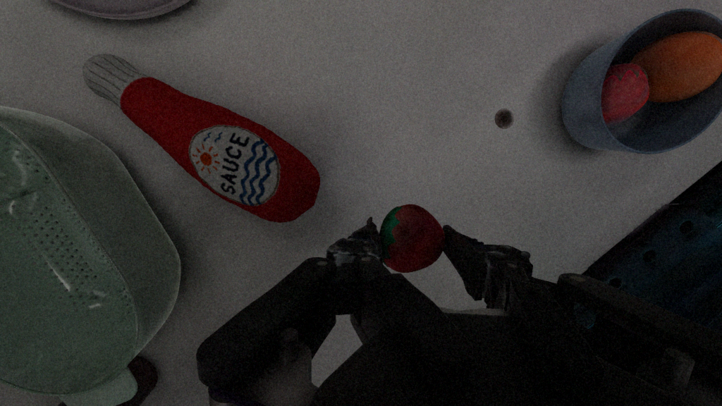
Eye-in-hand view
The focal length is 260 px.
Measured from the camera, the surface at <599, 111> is 9 inches away.
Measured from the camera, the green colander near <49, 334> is 11 inches away.
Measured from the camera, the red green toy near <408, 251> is 6 inches away.
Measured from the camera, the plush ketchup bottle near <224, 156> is 8 inches away.
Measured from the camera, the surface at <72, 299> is 12 inches away.
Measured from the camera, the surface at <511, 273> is 4 inches away.
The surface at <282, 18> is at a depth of 10 inches.
